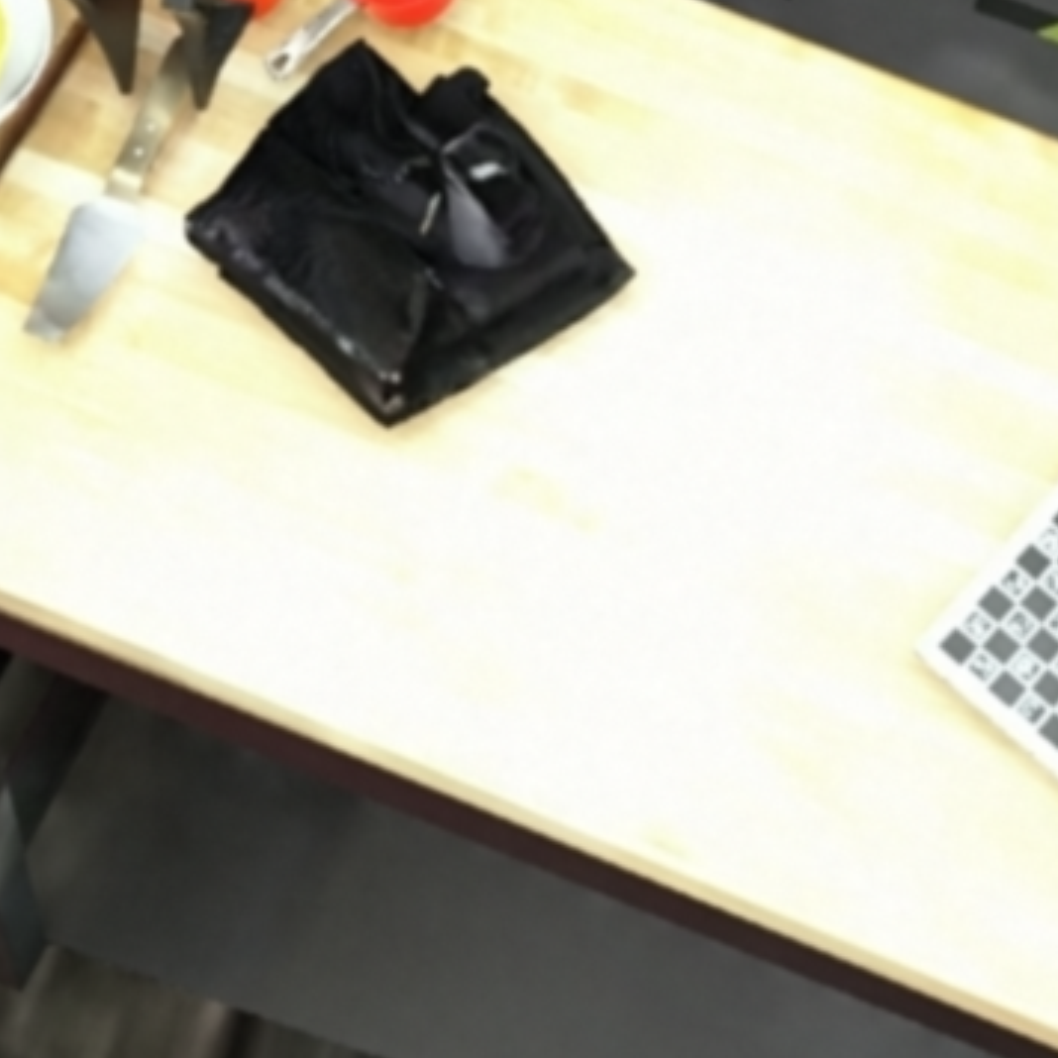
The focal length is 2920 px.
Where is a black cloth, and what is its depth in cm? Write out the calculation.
Location: (459, 248)
Edges: (288, 100), (503, 365)
Size in the image = sqrt((503 - 288)^2 + (365 - 100)^2) = 341 px
Real size: about 22.6 cm
Distance = focal length * real size / size in the image = 2920 * 22.6 / 341 = 193.5 cm
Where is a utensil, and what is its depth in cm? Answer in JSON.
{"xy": [87, 251], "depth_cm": 188.6}
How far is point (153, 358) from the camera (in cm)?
185.9
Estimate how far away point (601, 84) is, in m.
2.011
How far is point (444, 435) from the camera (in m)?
1.864
